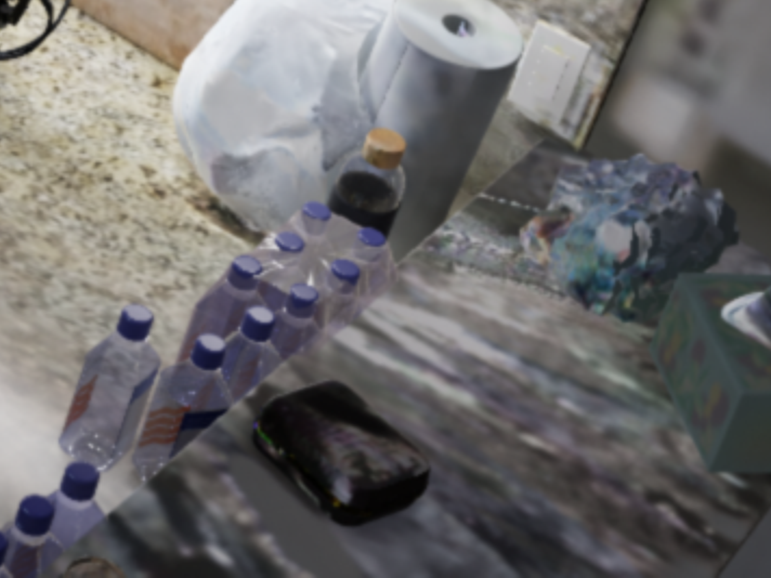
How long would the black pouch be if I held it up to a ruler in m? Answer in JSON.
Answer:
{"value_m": 0.16}
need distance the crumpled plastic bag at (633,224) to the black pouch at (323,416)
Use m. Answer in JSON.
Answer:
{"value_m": 0.45}
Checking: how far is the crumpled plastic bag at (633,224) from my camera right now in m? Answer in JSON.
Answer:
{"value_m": 2.81}
